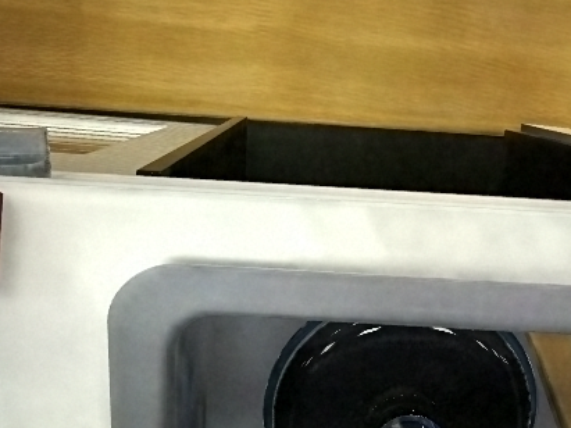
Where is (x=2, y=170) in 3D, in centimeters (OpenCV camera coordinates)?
(-9.6, -1.5, 19.9)

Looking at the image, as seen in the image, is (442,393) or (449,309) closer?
(449,309)

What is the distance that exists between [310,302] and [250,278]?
0.018 meters

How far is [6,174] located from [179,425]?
0.341 feet

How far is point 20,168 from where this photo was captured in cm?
20.3

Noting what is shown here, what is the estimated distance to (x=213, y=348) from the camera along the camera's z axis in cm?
24.3

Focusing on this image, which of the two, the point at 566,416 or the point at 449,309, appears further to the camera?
the point at 566,416

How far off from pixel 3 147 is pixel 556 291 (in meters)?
0.194

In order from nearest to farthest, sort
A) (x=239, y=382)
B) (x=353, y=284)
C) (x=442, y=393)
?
(x=353, y=284), (x=442, y=393), (x=239, y=382)

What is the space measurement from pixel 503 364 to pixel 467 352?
0.057 feet

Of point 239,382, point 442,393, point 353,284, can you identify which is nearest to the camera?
point 353,284

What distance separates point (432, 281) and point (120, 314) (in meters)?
0.089

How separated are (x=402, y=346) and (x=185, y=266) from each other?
0.107m

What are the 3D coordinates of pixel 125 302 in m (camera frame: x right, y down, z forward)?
(-0.045, 0.025, 0.161)

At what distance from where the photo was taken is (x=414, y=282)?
15.6 centimetres

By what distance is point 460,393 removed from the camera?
0.742 feet

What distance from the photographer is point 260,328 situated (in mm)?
243

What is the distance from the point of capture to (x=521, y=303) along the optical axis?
6.14 inches

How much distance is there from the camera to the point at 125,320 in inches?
6.39

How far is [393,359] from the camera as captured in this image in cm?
22.4

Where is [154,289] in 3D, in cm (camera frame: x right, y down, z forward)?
(-3.6, 2.1, 15.9)

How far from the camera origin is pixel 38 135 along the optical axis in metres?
0.213

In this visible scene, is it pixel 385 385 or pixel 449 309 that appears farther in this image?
pixel 385 385
